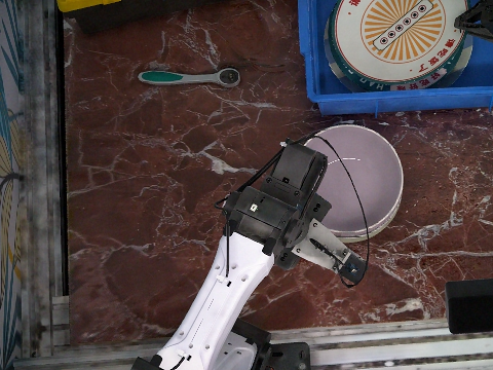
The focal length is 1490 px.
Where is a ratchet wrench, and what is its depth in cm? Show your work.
Pixel: (224, 78)
Edges: (137, 77), (240, 77)
Apparent span = 240 − 137 = 103 px
Actual span ≈ 15.1 cm
Distance = focal length × actual span / apparent span = 1490 × 15.1 / 103 = 218.4 cm
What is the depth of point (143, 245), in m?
2.131
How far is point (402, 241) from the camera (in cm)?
212.8
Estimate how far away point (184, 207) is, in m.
2.147
